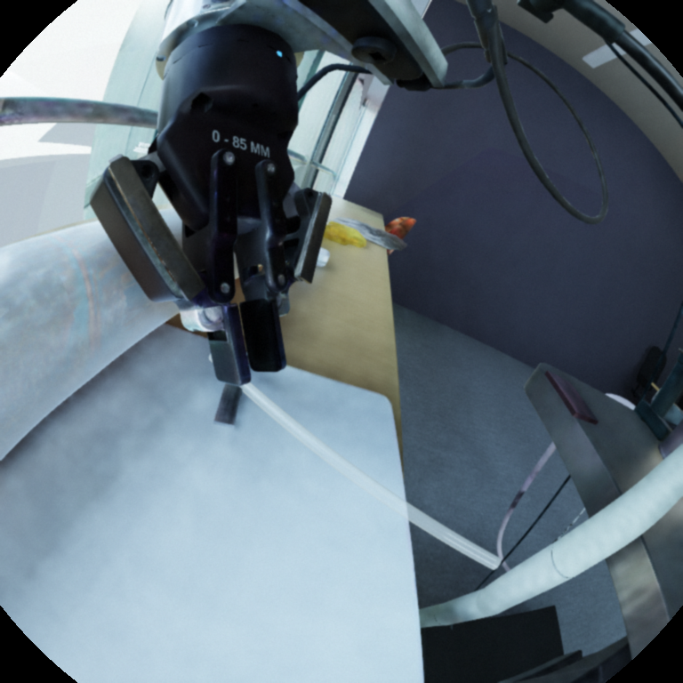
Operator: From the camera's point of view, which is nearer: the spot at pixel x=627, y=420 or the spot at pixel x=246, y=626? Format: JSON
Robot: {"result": "spot at pixel x=246, y=626"}
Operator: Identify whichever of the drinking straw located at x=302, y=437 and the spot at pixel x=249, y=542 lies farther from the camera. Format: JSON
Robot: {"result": "drinking straw located at x=302, y=437"}
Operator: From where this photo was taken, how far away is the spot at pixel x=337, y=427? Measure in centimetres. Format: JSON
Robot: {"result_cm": 14.5}
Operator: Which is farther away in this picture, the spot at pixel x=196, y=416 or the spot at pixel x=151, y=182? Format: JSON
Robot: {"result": "spot at pixel x=196, y=416"}
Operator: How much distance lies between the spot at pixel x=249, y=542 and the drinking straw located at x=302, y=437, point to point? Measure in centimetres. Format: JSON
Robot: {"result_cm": 5.5}
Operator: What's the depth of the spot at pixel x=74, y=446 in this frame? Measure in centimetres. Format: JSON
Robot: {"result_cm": 7.6}
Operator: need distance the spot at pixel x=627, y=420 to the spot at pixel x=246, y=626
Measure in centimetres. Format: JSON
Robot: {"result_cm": 23.1}
